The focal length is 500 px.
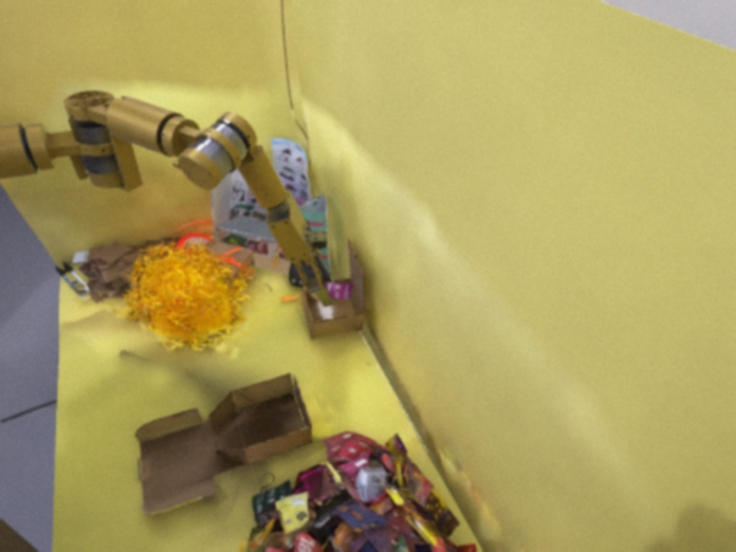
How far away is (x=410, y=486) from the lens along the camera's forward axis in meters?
0.717

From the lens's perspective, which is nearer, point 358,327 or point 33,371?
point 358,327

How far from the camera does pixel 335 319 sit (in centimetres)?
98.7

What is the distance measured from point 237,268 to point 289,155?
0.291 m

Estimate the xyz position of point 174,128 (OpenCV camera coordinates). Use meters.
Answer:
(-0.276, -0.210, 0.714)

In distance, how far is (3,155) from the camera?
2.502 feet

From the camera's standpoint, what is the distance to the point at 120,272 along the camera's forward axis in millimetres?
1076

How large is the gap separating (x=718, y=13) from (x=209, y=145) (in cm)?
58.1

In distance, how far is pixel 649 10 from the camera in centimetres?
47.7

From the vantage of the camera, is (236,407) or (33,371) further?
(33,371)

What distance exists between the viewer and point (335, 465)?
0.780 meters

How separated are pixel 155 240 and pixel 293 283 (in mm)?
357

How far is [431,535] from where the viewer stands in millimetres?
676

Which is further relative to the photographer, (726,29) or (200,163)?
(200,163)

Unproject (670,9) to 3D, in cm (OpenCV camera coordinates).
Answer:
(27.8, -24.5, 46.0)

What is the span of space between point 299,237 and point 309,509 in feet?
1.379

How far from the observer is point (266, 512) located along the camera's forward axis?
2.430 ft
